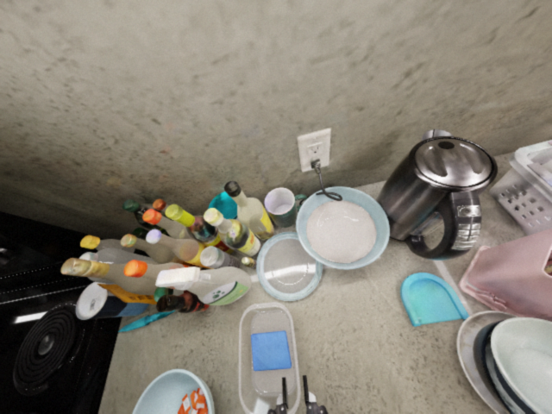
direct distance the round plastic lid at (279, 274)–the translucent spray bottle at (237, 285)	5.1 in.
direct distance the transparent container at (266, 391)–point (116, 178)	23.4 in.
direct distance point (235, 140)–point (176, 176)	7.3 in.
